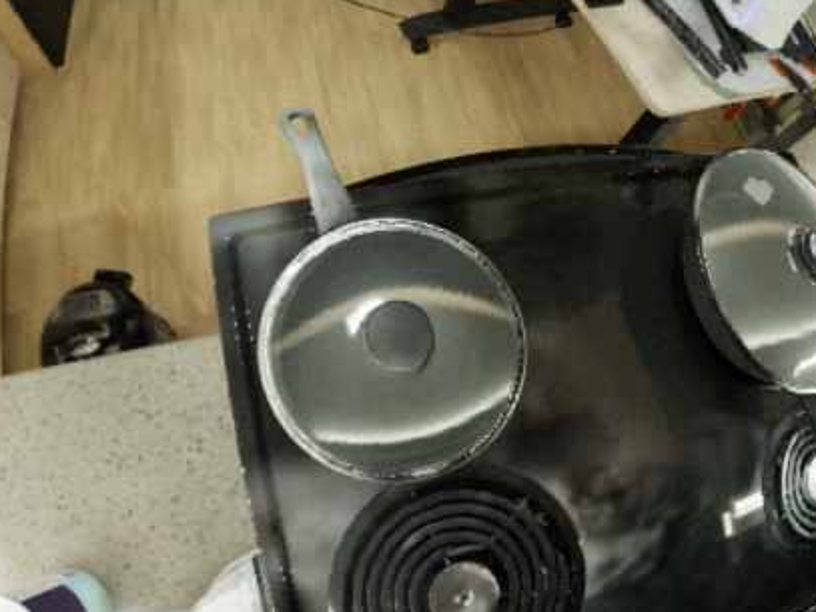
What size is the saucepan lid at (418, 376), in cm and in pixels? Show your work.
Physical span ≈ 18.8 cm
Endpoints: (299, 257), (485, 443)
Span in pixels = sqrt((485 - 299)^2 + (443 - 257)^2) = 263 px
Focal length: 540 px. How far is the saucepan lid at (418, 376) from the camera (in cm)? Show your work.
Distance from the camera = focal length * physical span / span in pixels = 540 * 18.8 / 263 = 38.6 cm
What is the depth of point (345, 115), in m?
1.559
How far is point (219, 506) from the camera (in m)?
0.493
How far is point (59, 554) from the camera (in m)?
0.474
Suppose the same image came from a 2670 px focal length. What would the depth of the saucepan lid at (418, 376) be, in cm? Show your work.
Distance from the camera = focal length * physical span / span in pixels = 2670 * 18.8 / 263 = 190.9 cm
